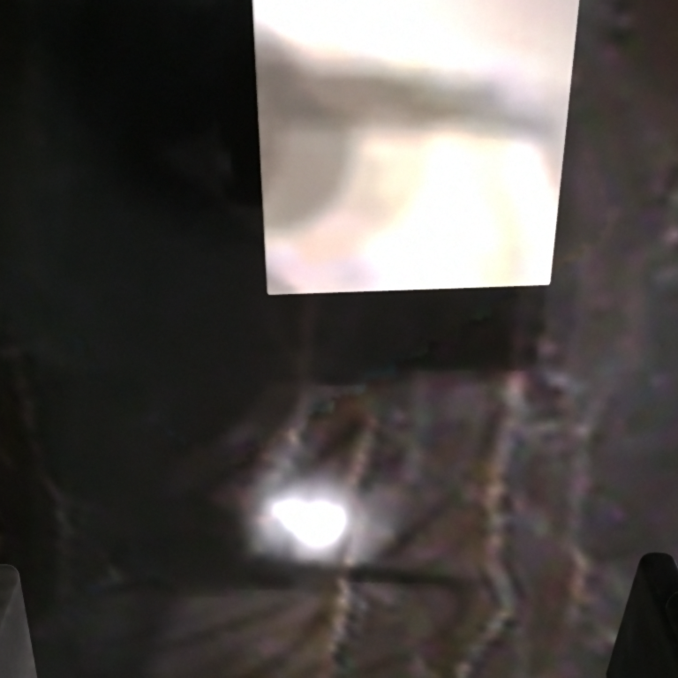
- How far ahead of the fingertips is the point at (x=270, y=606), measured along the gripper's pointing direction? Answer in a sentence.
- In the pointing direction, the distance still to close between the jaws and the point at (x=270, y=606) is 8.7 cm.
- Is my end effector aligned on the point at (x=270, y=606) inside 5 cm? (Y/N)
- N
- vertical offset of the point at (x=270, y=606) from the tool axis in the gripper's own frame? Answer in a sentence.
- The TCP, moving up or down in the end effector's frame to center on the point at (x=270, y=606), needs to go 9.8 cm down.
